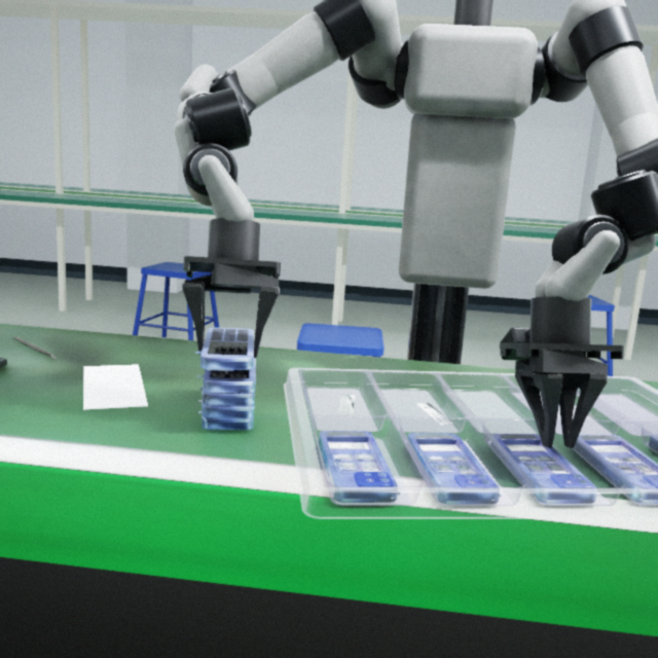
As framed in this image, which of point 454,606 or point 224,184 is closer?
point 454,606

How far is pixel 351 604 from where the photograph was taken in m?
0.447

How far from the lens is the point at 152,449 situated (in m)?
0.661

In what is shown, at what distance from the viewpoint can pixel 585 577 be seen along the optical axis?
49.5cm

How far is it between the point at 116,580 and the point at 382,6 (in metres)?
0.864

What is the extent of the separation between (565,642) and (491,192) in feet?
2.697

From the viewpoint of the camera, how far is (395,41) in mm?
1065

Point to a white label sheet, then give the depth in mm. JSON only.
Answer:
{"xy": [126, 386], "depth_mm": 832}

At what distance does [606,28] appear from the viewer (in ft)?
3.134

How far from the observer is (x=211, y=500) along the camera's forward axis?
57.2 centimetres

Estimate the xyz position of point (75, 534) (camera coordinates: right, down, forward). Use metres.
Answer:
(-0.188, 0.152, 0.509)

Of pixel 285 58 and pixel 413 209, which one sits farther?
pixel 413 209

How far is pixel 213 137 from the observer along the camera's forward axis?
0.738m

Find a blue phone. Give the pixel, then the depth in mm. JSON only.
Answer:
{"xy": [221, 356], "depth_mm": 701}

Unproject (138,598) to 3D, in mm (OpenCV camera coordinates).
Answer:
(-122, 173, 438)

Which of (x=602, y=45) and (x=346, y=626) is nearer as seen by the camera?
(x=346, y=626)

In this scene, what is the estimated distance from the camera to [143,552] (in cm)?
49.0

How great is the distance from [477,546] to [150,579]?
243 millimetres

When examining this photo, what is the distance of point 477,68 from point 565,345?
1.916 ft
